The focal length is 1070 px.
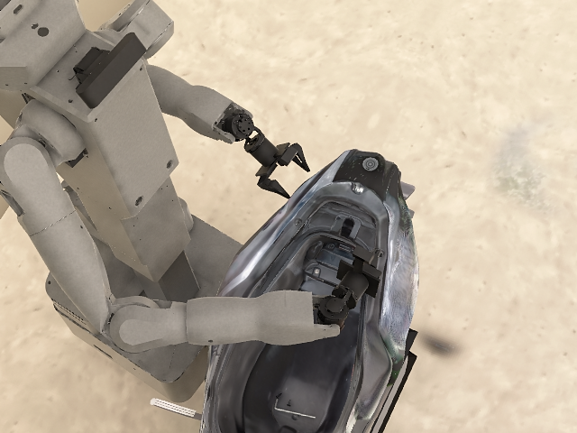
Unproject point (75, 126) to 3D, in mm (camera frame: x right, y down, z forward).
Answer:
(-451, -190, 2267)

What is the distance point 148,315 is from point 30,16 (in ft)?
2.214

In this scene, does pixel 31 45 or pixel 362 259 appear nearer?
pixel 31 45

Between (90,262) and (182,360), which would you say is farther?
(182,360)

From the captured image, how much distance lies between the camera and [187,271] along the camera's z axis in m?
3.168

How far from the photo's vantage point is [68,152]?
2.300 m

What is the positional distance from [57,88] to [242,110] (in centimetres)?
54.5

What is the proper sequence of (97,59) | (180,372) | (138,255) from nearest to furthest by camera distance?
1. (97,59)
2. (138,255)
3. (180,372)

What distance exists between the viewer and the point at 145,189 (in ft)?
8.320

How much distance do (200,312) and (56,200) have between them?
0.389m

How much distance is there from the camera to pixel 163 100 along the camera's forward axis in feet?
8.890

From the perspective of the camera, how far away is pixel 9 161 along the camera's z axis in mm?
2232

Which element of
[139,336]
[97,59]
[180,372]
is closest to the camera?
[97,59]

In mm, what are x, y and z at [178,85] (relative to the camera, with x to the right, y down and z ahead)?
(-279, -332, 2708)

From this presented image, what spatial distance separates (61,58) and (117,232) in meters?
0.615

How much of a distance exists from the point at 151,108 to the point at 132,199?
0.808 feet

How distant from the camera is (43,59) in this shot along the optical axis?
7.290 ft

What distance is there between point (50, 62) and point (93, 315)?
0.545 metres

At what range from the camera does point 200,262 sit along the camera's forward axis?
3353 mm

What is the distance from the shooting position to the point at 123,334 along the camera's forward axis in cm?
230.2

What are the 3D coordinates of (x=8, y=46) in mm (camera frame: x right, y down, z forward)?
(-574, -348, 2196)

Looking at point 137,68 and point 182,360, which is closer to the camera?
point 137,68

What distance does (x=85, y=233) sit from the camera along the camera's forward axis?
7.570 feet
